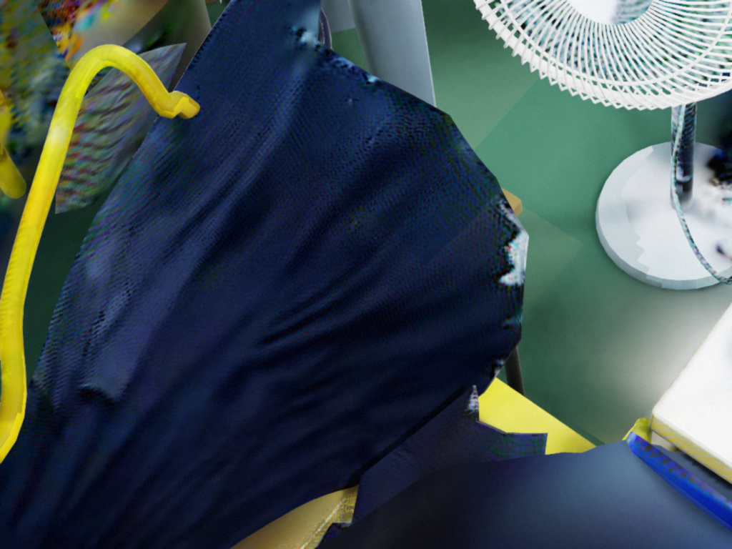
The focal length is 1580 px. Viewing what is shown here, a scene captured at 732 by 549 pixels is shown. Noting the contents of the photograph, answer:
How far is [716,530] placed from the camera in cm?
150.3

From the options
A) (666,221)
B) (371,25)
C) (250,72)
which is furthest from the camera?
(666,221)

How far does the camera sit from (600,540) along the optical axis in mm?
1471

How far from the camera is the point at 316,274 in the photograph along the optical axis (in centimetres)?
167.2

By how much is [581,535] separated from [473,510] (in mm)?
103

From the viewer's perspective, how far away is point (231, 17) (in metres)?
1.793

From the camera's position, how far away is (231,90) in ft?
5.695

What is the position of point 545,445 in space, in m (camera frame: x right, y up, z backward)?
(0.172, -0.165, -1.522)

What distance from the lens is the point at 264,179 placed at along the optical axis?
1699 mm

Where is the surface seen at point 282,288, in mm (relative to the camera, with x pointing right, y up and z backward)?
(-88, -15, -1667)

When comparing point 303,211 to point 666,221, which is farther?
point 666,221

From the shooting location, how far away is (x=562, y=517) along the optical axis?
57.82 inches

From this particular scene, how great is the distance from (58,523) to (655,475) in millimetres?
591

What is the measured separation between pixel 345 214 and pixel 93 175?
31.8 centimetres

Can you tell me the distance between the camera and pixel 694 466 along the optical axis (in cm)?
155.5

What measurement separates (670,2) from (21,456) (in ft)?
2.646

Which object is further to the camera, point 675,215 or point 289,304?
point 675,215
